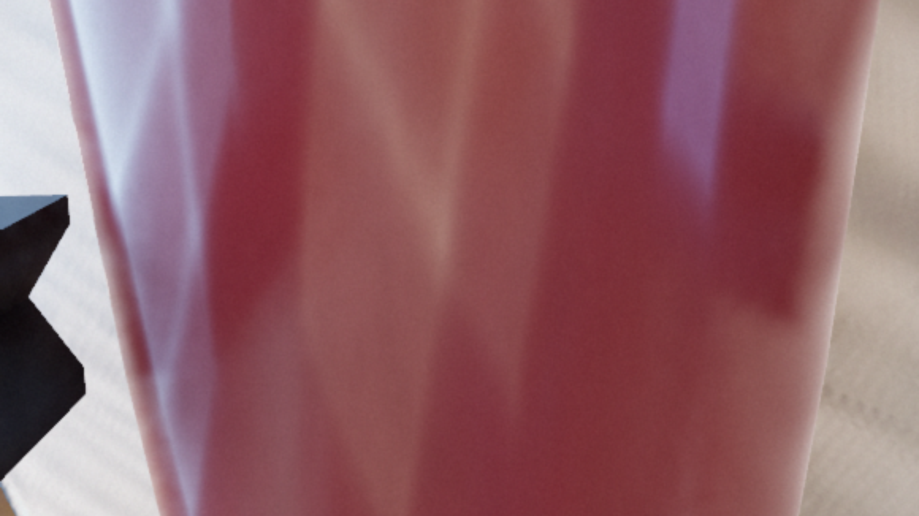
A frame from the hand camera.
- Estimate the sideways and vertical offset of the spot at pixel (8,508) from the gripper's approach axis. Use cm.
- left 21.0cm; down 19.6cm
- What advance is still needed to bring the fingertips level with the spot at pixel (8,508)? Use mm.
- 305mm
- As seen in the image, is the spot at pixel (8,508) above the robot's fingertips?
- no
